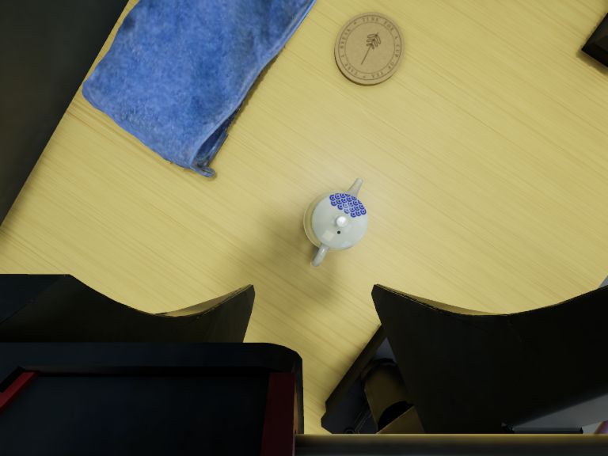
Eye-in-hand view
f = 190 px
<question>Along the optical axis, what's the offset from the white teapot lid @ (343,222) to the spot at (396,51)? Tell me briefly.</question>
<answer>Depth difference is 0.067 metres.</answer>
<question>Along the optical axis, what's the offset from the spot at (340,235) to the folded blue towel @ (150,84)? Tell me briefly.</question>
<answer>Depth difference is 0.033 metres.</answer>
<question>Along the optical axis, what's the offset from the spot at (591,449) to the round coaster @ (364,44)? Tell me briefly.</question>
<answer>Depth difference is 0.248 metres.</answer>
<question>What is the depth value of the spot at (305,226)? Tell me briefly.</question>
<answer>0.257 metres from the camera.</answer>
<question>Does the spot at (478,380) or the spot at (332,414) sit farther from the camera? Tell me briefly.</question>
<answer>The spot at (332,414) sits farther back.</answer>
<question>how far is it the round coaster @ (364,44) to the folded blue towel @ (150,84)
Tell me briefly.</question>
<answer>Somewhere around 0.291 metres.</answer>
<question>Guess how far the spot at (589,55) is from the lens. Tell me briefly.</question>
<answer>It's about 0.263 metres away.</answer>
